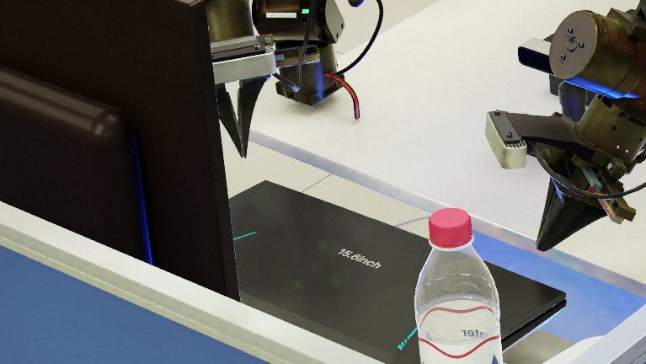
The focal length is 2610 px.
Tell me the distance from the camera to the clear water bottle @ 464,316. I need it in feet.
6.5 ft

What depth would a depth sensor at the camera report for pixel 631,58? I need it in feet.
7.2 ft

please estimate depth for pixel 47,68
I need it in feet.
6.2 ft

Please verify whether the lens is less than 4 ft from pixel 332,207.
no

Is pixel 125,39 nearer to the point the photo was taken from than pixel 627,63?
yes

